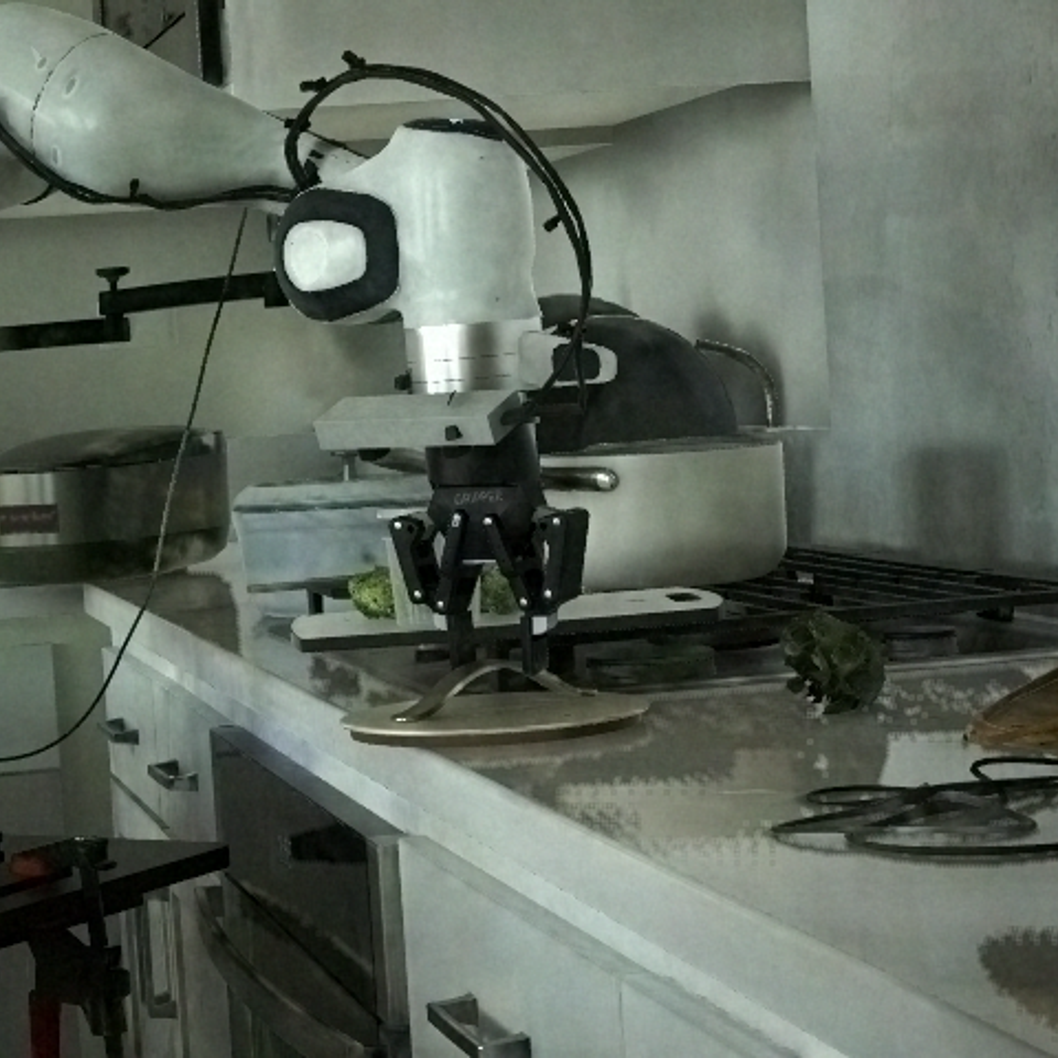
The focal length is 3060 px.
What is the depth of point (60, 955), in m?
2.462
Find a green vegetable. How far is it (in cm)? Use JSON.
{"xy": [849, 686], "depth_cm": 194.5}
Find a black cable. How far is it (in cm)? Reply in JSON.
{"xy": [942, 801], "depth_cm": 150.4}
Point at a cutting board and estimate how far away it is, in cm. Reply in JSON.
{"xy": [607, 618], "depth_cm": 209.7}
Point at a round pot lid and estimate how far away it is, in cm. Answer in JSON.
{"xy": [547, 717], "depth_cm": 192.2}
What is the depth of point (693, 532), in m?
2.416
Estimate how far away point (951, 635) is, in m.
2.277
